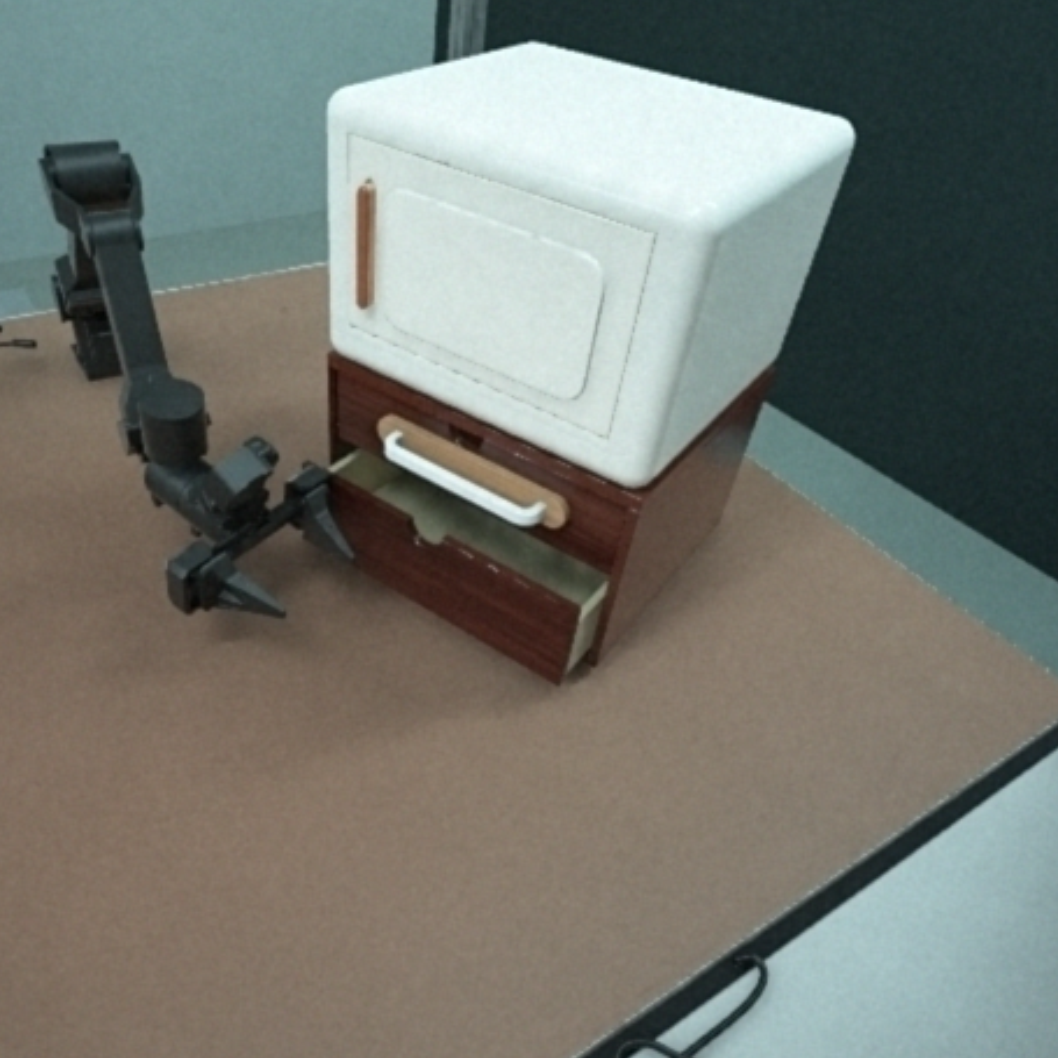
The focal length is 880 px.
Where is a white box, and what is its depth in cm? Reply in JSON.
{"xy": [563, 319], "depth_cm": 65.7}
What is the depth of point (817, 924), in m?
0.689
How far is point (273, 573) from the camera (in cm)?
91.7
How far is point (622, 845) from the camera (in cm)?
71.2
